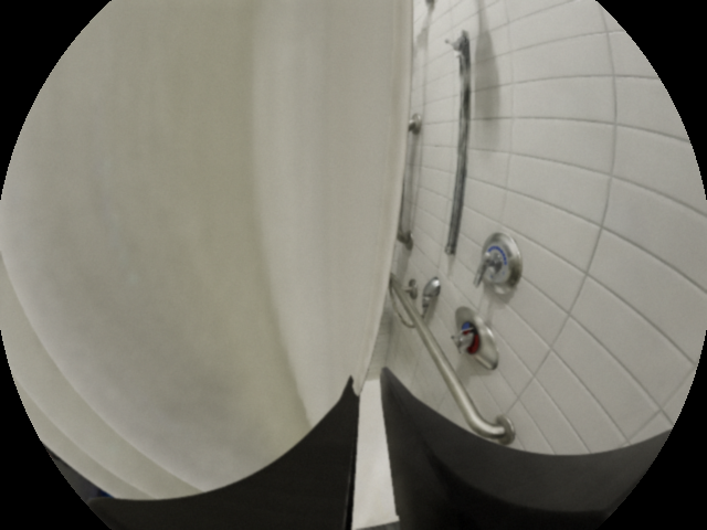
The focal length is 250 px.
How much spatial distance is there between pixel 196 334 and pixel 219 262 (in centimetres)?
3.6

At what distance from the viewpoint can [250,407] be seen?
133 millimetres

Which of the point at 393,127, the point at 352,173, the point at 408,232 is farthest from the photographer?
the point at 408,232

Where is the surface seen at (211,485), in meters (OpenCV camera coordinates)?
(-0.096, 0.150, 0.100)

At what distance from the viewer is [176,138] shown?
68 millimetres

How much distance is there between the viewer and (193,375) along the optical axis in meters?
0.089

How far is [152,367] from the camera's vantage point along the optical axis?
6.9 cm

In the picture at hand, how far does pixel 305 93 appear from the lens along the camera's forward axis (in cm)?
10.9

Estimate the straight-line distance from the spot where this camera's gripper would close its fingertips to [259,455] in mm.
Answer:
121

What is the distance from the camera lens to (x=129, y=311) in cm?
6.0

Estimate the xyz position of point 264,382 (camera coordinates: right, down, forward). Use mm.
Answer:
(-64, 84, 156)

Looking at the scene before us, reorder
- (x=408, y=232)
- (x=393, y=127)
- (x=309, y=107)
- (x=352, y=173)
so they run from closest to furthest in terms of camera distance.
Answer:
1. (x=393, y=127)
2. (x=352, y=173)
3. (x=309, y=107)
4. (x=408, y=232)

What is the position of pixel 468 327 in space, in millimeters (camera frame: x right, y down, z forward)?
(290, 157, 562)

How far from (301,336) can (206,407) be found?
9.6 cm

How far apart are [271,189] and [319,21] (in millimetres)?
102

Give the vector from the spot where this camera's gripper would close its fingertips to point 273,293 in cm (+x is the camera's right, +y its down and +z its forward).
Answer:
(-6.0, -3.4, 4.4)

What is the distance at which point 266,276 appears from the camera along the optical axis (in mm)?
149

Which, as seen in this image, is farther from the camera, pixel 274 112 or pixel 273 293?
pixel 273 293

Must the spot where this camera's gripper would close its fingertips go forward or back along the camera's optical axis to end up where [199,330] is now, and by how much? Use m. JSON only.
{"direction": "back", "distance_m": 0.019}

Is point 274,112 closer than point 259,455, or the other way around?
point 274,112

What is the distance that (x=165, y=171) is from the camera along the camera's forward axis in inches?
2.65

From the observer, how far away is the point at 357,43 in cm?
6.0

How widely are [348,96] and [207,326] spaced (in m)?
0.114

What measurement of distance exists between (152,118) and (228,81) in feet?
0.155

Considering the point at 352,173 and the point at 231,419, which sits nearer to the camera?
the point at 352,173

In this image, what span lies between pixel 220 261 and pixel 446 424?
11.3 cm

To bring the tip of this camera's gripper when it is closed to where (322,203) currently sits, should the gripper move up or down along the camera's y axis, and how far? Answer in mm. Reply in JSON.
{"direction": "up", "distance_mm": 86}
